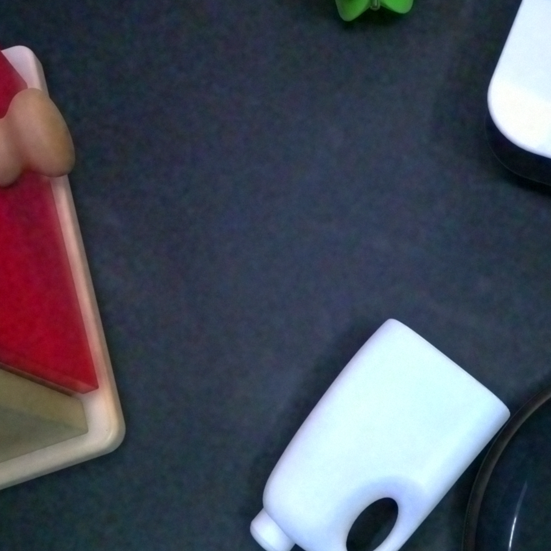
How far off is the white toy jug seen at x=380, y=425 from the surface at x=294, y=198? Around 8.6 centimeters
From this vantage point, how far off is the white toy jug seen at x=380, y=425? Around 17.3 centimeters
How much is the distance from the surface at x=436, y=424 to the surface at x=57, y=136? Around 12.0 centimeters
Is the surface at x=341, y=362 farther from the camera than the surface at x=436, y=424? Yes
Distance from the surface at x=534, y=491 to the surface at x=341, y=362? Around 6.4 centimeters
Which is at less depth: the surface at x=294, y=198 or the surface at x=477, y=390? The surface at x=477, y=390
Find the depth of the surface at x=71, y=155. Around 18.2 centimeters
